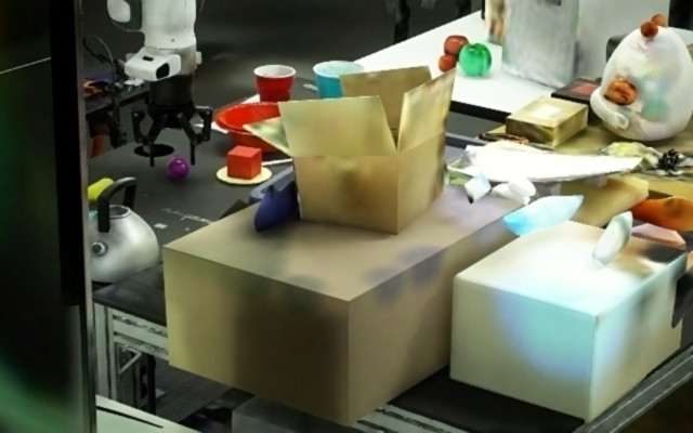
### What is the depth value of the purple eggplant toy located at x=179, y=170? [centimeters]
326

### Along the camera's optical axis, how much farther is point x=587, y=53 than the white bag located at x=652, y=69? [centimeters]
69

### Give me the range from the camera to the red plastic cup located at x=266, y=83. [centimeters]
352

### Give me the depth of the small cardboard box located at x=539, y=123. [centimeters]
338

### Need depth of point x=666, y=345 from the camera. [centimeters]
244

